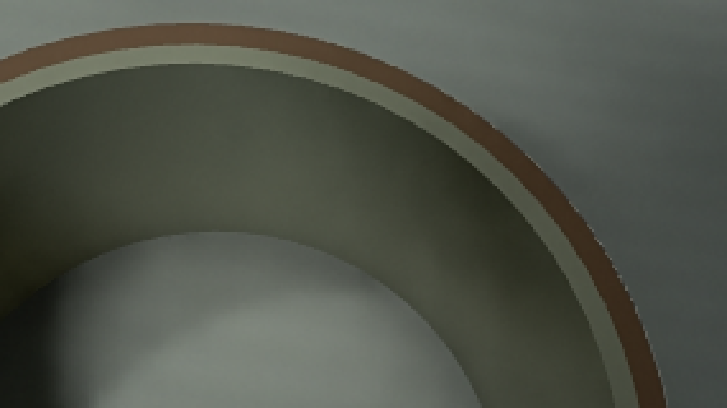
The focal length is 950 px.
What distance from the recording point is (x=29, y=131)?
98 millimetres

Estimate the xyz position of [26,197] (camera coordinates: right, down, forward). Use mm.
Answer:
(-39, -1, 108)

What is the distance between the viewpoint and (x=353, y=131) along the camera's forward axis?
0.103 m

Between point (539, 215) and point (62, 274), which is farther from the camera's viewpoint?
point (62, 274)

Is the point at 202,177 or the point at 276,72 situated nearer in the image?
the point at 276,72

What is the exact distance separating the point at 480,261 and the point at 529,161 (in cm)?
1.6

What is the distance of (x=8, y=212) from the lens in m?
0.109

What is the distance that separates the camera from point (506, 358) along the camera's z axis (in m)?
0.113

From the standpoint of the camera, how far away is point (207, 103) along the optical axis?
4.06 inches

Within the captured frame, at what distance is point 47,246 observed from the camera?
0.121 m

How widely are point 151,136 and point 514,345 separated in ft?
0.157

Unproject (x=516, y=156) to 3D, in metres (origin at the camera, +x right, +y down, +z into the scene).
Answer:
(0.015, -0.005, 0.095)

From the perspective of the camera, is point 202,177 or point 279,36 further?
point 202,177

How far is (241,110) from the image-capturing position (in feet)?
0.343

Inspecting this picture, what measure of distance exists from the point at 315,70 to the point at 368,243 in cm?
3.5

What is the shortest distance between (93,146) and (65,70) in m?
0.014

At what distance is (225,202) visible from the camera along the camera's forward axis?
0.414 feet

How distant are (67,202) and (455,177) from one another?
0.048 m

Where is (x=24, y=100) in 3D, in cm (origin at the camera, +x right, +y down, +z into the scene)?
(-3.3, -1.0, 9.3)

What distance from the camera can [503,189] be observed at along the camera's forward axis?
94 mm

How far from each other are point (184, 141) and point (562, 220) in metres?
0.044
